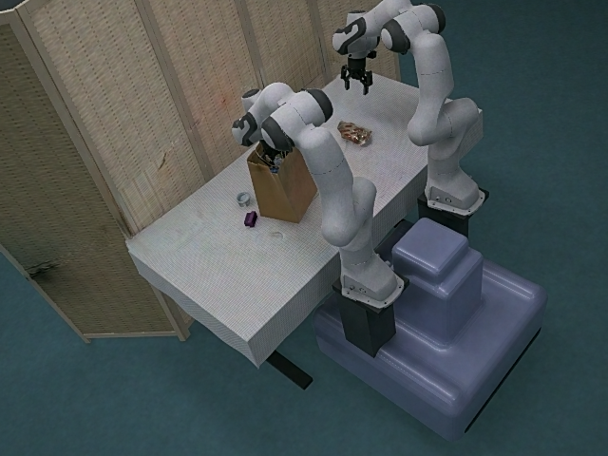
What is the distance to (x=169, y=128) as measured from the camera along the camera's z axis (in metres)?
2.447

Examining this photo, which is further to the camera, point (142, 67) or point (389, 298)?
point (142, 67)

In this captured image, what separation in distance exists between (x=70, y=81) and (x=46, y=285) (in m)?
1.091

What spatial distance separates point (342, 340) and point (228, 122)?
1108 mm

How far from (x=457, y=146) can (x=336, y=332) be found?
0.862 m

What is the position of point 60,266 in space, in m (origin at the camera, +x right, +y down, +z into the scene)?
(-1.045, 0.165, 2.584)

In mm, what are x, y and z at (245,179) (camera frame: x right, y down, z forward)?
(-250, -209, 2573)

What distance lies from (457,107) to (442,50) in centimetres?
21.3

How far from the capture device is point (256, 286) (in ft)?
7.098

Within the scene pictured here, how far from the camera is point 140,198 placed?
2419 mm

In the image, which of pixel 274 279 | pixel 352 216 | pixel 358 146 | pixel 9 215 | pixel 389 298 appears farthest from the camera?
pixel 358 146

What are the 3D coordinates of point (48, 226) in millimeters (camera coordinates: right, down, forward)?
(-1015, -6, 2396)

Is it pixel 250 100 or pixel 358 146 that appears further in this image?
pixel 358 146

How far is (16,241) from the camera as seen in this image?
2465 mm

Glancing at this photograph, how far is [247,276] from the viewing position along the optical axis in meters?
2.202

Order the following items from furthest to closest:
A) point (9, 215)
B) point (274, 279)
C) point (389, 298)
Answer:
1. point (9, 215)
2. point (274, 279)
3. point (389, 298)

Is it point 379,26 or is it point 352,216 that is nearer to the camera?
point 352,216

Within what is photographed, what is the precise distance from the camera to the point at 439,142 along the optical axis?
2.117 meters

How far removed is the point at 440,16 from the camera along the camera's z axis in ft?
6.322

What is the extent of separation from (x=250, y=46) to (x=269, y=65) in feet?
0.586

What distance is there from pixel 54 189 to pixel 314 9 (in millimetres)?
1527

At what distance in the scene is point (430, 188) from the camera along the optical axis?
7.249ft

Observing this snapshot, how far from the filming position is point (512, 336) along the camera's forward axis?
88.89 inches
